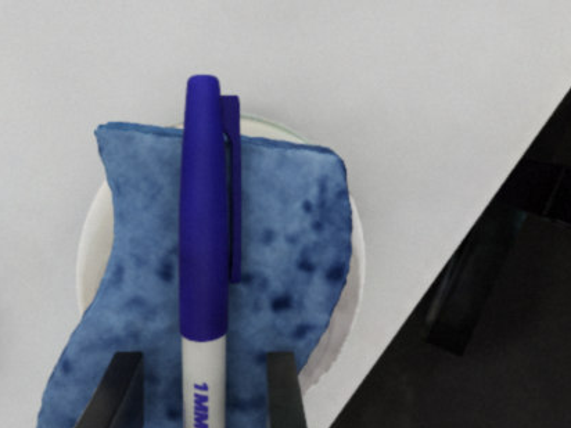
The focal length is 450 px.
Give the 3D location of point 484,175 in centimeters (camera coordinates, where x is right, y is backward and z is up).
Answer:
(10.0, -23.9, 2.6)

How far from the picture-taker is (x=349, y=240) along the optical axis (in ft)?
0.41

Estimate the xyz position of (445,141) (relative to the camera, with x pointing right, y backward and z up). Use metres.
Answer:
(0.080, -0.233, 0.043)

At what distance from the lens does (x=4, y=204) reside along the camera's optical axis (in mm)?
222

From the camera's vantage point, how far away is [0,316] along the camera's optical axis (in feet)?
0.78

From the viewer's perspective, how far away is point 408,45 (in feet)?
0.72

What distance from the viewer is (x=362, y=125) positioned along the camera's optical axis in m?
0.23

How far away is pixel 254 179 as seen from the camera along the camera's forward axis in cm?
11.7

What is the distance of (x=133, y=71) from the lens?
210 mm

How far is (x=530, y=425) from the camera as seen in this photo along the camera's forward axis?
3.406 ft

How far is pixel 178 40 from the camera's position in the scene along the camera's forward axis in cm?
20.8

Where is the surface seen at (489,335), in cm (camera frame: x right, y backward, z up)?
(39.0, -98.3, -20.7)
